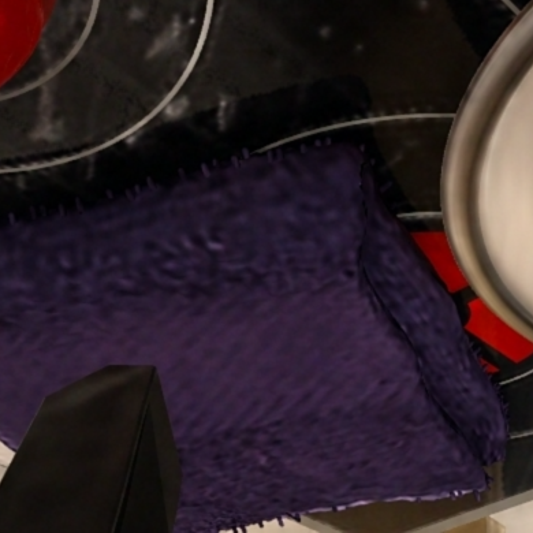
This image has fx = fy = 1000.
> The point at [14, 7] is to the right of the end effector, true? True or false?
False
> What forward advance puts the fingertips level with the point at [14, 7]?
2.2 centimeters from the fingertips.
